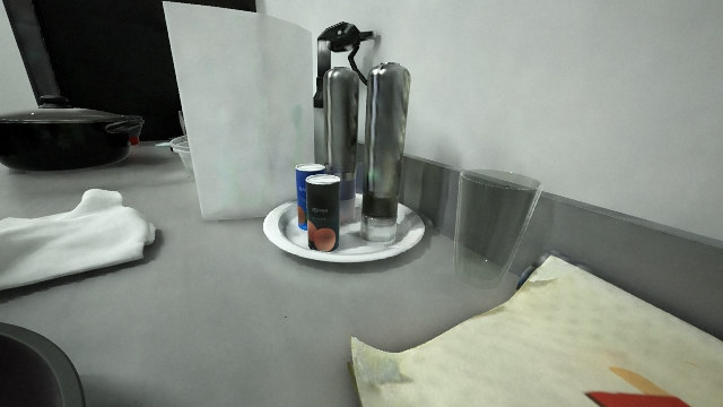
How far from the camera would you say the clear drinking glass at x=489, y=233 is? about 254 mm
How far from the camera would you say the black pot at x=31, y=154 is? about 570 mm
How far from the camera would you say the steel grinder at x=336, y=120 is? about 363 mm
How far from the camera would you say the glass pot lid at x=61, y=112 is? about 609 mm
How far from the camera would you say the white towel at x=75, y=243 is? about 288 mm
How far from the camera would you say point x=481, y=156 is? about 347 mm
